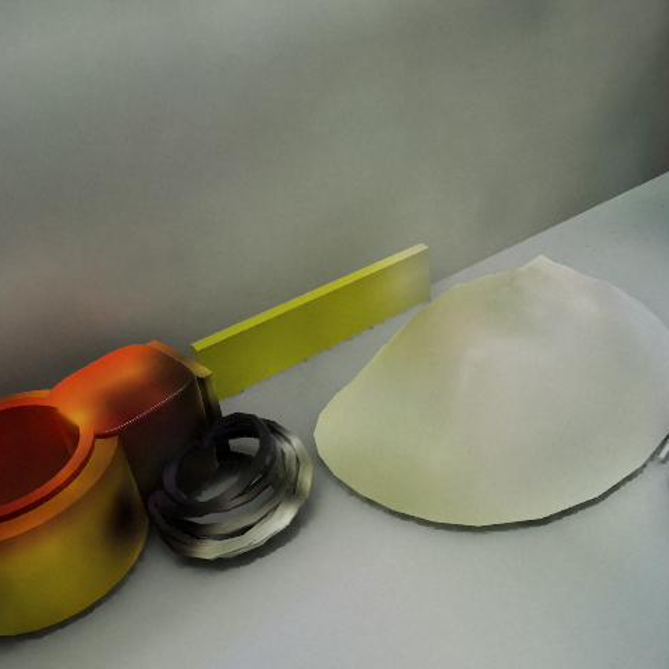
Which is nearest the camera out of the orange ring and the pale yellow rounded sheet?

In this photo, of the orange ring and the pale yellow rounded sheet, the one closer to the camera is the orange ring.

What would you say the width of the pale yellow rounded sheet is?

The pale yellow rounded sheet measures 11.1 centimetres across.

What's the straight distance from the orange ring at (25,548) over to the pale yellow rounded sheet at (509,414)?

Going straight from the orange ring at (25,548) to the pale yellow rounded sheet at (509,414) covers 18.8 centimetres.

